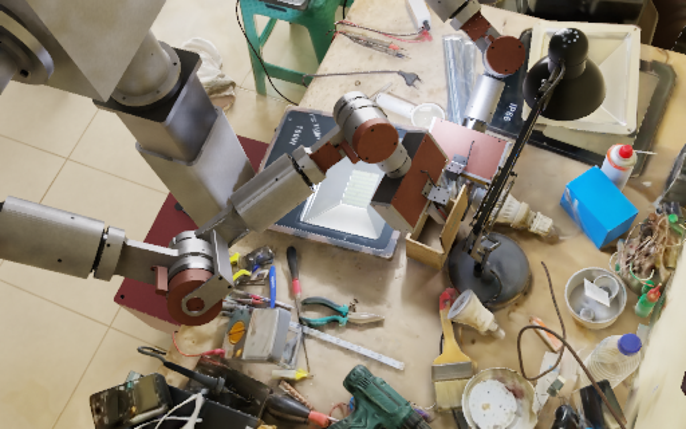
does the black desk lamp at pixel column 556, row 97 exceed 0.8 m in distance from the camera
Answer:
Yes.
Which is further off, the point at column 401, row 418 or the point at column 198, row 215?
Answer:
point at column 198, row 215
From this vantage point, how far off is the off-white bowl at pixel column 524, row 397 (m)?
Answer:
1.22
